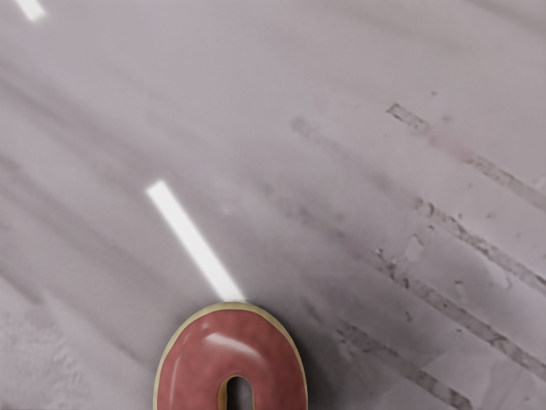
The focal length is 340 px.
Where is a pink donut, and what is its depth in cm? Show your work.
Pixel: (217, 354)
Edge pixels: (162, 355), (299, 355)
Span in the image = 299 − 162 = 137 px
Physical span ≈ 7.6 cm
Distance from the camera = focal length × physical span ÷ span in the image = 340 × 7.6 ÷ 137 = 18.9 cm
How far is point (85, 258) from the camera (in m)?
0.215
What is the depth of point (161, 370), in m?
0.183
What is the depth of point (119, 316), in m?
0.211
